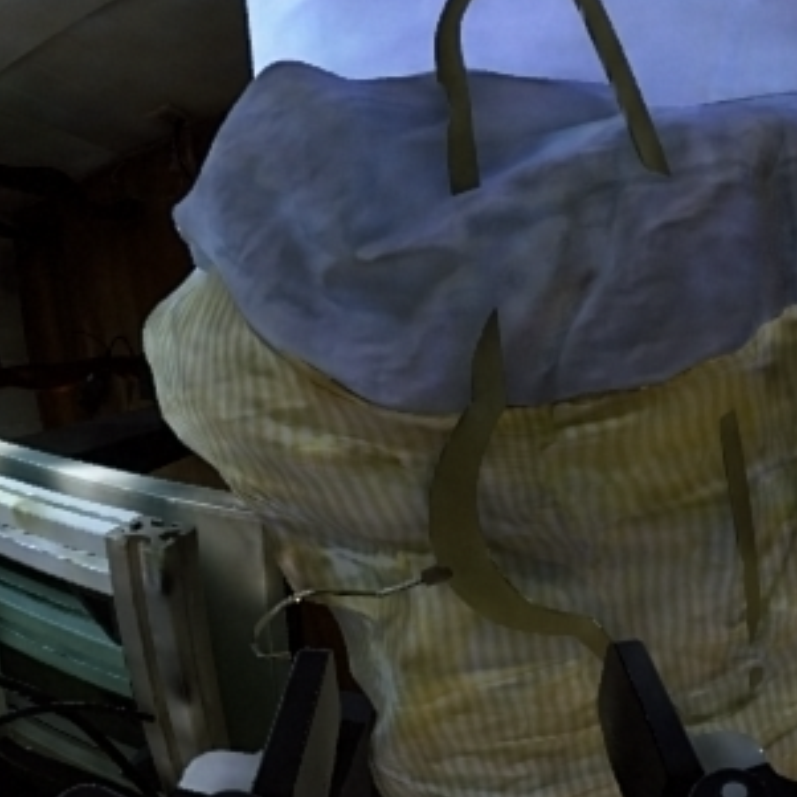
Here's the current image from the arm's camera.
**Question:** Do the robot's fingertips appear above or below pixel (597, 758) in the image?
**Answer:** above

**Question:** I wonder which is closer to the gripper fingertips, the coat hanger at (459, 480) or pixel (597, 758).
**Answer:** the coat hanger at (459, 480)

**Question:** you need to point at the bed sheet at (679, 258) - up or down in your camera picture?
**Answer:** up

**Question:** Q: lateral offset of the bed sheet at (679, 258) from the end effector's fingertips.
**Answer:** right: 80 millimetres

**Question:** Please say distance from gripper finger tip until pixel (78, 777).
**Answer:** 298 millimetres

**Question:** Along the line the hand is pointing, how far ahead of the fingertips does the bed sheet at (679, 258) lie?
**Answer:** 98 millimetres

